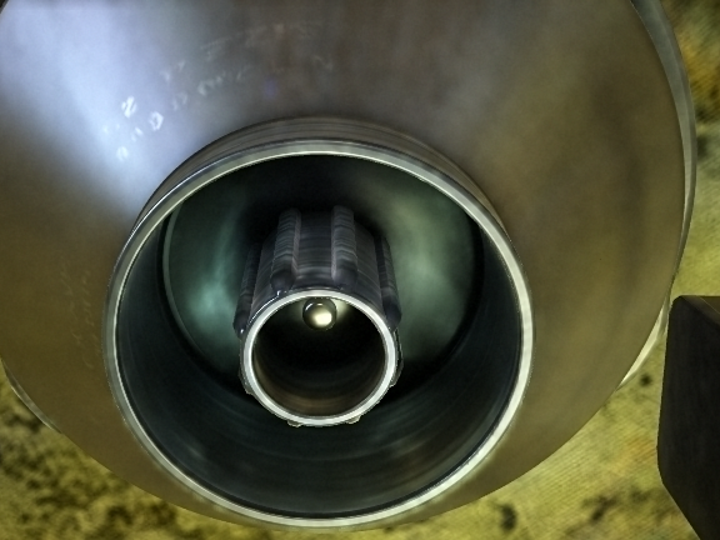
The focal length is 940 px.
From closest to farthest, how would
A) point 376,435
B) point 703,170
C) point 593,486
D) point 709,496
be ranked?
point 709,496, point 376,435, point 703,170, point 593,486

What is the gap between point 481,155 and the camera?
0.410ft

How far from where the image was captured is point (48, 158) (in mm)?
136

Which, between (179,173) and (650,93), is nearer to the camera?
(179,173)

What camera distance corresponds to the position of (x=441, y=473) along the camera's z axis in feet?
0.422

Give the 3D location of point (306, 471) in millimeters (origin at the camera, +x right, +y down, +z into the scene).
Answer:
(-8, 30, 139)

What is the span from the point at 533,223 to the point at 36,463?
148 millimetres

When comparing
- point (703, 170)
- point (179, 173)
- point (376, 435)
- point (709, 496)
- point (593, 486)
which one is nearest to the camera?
point (709, 496)

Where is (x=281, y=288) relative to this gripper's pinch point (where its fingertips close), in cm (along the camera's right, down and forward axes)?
(-0.6, -0.8, 0.2)

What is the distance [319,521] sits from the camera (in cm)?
12.9

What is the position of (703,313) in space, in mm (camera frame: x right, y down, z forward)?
(34, 4, 93)

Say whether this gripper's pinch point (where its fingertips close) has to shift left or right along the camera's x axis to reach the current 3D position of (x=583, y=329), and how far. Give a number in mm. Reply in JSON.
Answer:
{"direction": "right", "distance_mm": 39}

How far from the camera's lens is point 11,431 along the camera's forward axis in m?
0.220

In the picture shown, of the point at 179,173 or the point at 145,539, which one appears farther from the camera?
the point at 145,539

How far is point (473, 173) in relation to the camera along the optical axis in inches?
4.86

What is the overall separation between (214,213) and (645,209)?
6.9 centimetres

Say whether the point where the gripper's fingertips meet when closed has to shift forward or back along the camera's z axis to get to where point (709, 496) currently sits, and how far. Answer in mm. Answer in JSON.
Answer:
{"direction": "back", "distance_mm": 21}

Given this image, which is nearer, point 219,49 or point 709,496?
point 709,496

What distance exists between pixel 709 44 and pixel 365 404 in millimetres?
119

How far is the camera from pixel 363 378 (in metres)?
0.125

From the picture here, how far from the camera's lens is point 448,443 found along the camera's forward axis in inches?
5.23

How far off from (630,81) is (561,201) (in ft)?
0.086

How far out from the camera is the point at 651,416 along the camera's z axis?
22.4cm

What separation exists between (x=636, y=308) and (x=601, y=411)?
0.071 metres

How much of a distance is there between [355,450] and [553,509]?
0.108 m

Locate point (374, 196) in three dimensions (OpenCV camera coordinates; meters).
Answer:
(0.002, -0.011, 0.140)

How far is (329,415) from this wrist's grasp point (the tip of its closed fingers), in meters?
0.012
